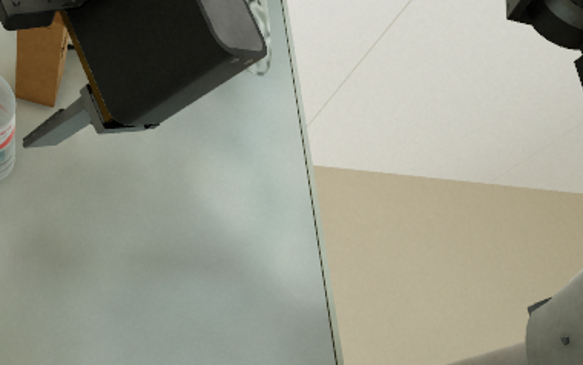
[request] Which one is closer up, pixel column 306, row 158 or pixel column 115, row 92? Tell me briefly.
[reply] It looks like pixel column 115, row 92 is nearer.
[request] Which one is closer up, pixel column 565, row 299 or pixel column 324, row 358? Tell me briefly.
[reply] It looks like pixel column 565, row 299 is nearer.
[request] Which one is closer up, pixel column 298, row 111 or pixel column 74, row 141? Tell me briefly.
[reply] It looks like pixel column 74, row 141 is nearer.
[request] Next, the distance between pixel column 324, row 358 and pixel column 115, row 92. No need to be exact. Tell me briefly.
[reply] Around 21 in, point to point.
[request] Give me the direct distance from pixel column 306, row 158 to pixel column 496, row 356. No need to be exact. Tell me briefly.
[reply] Around 14 in.
